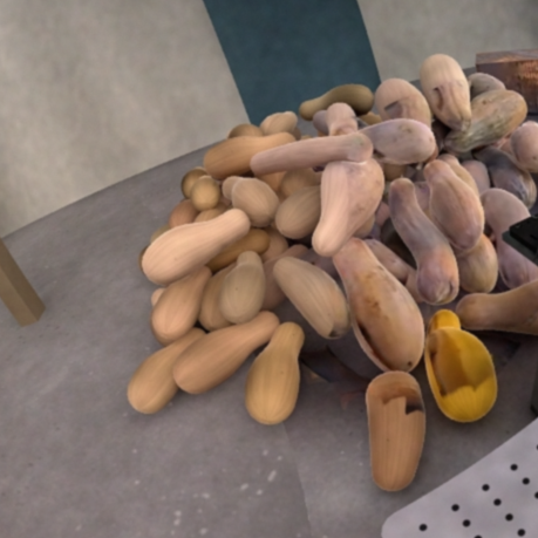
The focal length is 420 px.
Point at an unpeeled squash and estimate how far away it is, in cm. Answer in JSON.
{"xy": [378, 317], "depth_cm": 78.4}
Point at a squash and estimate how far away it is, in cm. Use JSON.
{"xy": [403, 431], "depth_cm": 62.5}
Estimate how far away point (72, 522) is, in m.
0.753
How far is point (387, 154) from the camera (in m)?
0.938
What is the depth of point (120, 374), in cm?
111.9
